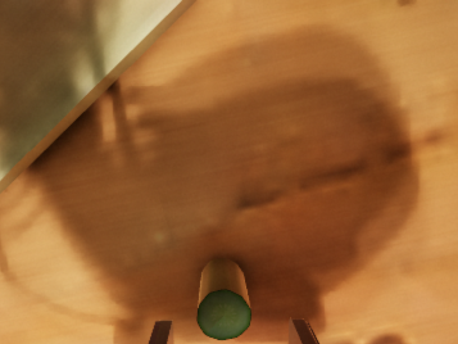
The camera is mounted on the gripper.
From the jaws, how far left or right is the surface at (119, 327)?
(A) left: 0.068m (B) right: 0.068m
Answer:
A
From the jaws, how far left or right is the surface at (296, 57)?
(A) right: 0.039m (B) left: 0.039m
Answer:
A
Depth of the surface at (119, 327) from the viewer?
(A) 0.067m (B) 0.114m (C) 0.039m (D) 0.194m
Answer:
D
If I want the jaws centered on the surface at (296, 57) vertically in the wrist view, how far up or down do I go?
(A) up: 0.131m (B) down: 0.131m
Answer:
A
The surface at (296, 57): still ahead of the fingertips after they advance 0.04m in the direction they face?
(A) No (B) Yes
Answer:
B
